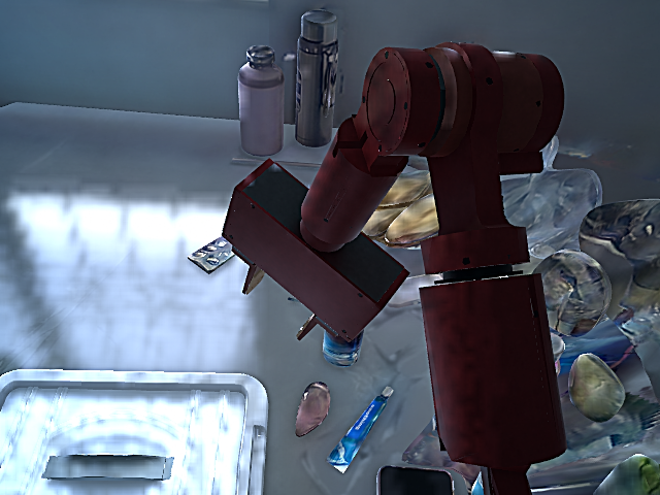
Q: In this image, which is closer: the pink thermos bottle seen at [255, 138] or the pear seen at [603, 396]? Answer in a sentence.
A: The nearer to the camera, of the pink thermos bottle seen at [255, 138] and the pear seen at [603, 396], is the pear.
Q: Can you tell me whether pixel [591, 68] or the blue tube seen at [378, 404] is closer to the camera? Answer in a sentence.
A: Between pixel [591, 68] and the blue tube seen at [378, 404], the one closer to the camera is the blue tube seen at [378, 404].
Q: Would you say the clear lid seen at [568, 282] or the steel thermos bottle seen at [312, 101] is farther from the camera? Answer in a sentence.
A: Of the clear lid seen at [568, 282] and the steel thermos bottle seen at [312, 101], the more remote from the camera is the steel thermos bottle.
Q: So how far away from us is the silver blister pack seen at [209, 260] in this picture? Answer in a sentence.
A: The camera sees the silver blister pack seen at [209, 260] at a depth of 82.7 centimetres.
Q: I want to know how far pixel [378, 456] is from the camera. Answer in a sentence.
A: As far as I can tell, pixel [378, 456] is 63.3 centimetres from the camera.
